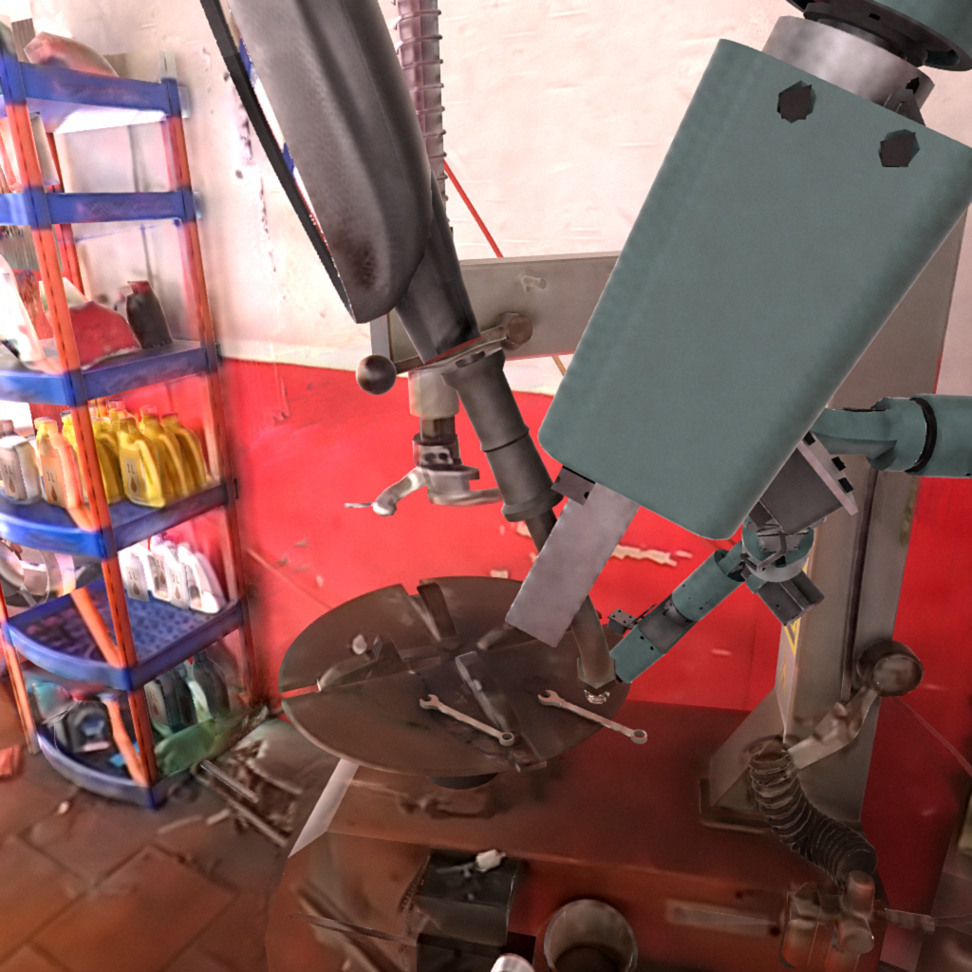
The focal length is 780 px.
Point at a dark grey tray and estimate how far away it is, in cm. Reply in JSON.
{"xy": [468, 903], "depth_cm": 107.7}
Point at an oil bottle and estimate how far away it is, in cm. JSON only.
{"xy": [55, 463], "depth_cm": 187.2}
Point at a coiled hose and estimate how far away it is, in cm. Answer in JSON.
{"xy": [793, 823], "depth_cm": 110.0}
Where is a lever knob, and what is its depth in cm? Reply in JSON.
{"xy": [369, 374], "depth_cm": 71.3}
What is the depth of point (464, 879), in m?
1.116
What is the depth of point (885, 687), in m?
1.025
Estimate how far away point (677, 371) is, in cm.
13.4
